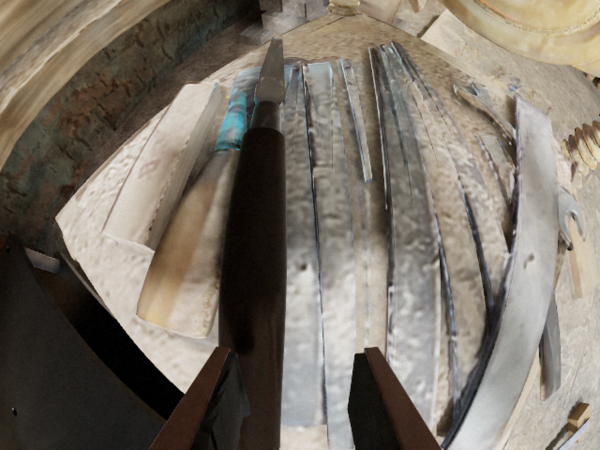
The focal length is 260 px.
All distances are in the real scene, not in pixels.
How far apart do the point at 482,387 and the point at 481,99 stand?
24.7 centimetres

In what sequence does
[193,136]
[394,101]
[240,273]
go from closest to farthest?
1. [240,273]
2. [193,136]
3. [394,101]

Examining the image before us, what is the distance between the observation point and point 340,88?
0.20 m

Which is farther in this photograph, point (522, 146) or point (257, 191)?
point (522, 146)

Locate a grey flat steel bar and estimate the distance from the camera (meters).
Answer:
(506, 336), 0.114 meters

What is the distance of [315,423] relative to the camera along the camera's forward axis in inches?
4.27

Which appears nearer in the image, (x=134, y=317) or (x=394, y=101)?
(x=134, y=317)

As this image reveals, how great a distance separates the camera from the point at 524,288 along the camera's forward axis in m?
0.12

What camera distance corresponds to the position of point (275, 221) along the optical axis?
0.12 meters

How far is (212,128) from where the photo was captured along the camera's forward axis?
18.2 centimetres

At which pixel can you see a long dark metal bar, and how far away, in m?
[409,219], 0.144 m

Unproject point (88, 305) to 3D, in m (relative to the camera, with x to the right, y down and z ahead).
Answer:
(-0.263, 0.100, 0.240)

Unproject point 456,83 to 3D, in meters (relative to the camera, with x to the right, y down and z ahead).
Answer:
(0.155, -0.140, 0.201)

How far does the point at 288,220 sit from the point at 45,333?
24.9cm

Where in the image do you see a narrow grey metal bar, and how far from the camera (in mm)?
[322,147], 165 mm

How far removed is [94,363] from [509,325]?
29.3cm

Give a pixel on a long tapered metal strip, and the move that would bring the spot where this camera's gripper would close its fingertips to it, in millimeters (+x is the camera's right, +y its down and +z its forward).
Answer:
[487,228], offset (129, -47, 78)

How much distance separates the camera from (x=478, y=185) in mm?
160

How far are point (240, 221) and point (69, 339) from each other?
19.4cm

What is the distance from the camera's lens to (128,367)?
0.715 ft

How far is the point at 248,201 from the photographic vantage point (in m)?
0.12

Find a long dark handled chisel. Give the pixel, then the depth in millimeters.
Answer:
(257, 307), 103 millimeters

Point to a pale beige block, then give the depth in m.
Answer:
(172, 137), 0.153 m
